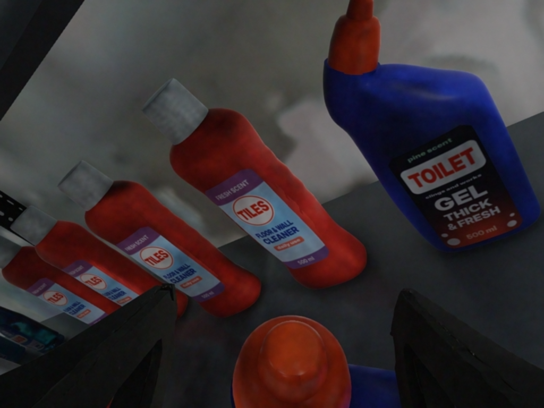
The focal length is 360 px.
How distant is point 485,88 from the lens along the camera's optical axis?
0.230m

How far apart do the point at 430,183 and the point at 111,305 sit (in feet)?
1.824

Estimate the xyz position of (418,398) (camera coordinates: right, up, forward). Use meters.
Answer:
(0.033, -0.043, 0.081)

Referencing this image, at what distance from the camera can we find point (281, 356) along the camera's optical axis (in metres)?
0.075

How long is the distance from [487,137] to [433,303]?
19.9 centimetres

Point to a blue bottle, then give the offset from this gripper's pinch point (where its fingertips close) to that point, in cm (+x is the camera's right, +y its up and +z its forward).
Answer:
[434,173], offset (11.3, 4.9, 16.1)

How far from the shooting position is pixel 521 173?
0.263m

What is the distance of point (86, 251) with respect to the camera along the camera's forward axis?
47.9 centimetres

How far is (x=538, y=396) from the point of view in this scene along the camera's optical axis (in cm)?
4.9

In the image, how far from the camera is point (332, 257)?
35.7cm

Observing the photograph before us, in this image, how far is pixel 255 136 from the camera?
29.9 centimetres

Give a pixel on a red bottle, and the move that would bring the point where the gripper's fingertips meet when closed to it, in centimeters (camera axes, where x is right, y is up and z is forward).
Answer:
(62, 249), offset (-27.1, -3.1, 36.8)

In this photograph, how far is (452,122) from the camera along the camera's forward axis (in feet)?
0.761

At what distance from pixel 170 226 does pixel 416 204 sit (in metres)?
0.250

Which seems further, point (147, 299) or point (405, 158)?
point (405, 158)

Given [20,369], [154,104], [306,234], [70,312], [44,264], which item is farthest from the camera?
[70,312]

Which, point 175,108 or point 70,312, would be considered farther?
point 70,312

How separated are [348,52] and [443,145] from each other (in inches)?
3.52

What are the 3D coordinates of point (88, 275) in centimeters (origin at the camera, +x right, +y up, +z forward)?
(-25.0, -9.8, 49.7)
